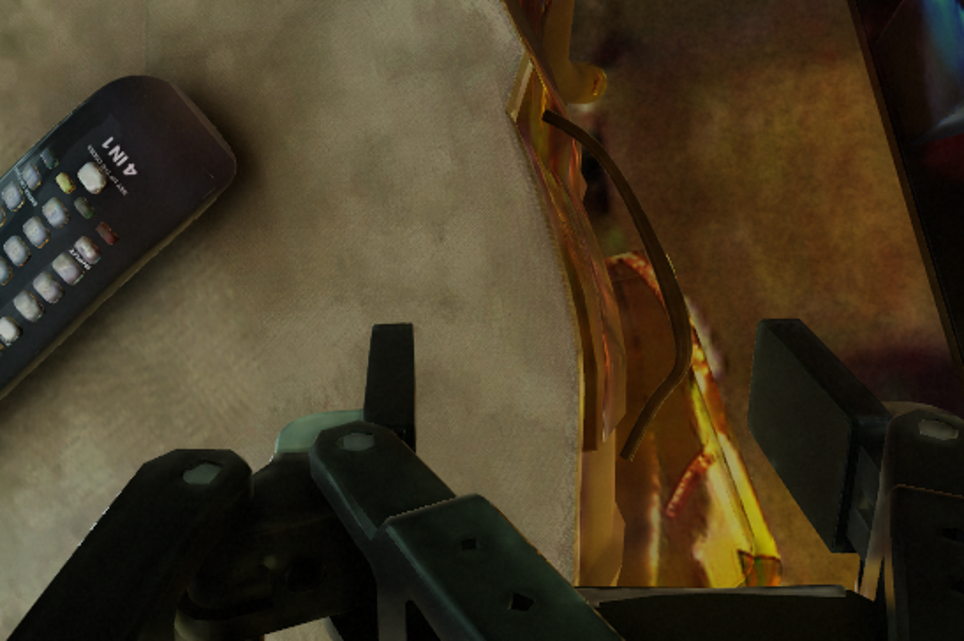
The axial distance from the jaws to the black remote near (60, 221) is 4.4 inches.
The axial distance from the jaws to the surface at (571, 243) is 6.0 inches.
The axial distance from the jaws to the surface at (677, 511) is 12.4 inches.
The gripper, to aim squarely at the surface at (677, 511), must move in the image down.
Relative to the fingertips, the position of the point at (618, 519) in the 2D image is lower.
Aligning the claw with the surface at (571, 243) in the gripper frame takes 1.0 inches right and 1.2 inches down.
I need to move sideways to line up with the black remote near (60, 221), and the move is 5.0 inches left.
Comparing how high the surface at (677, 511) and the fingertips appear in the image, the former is lower.
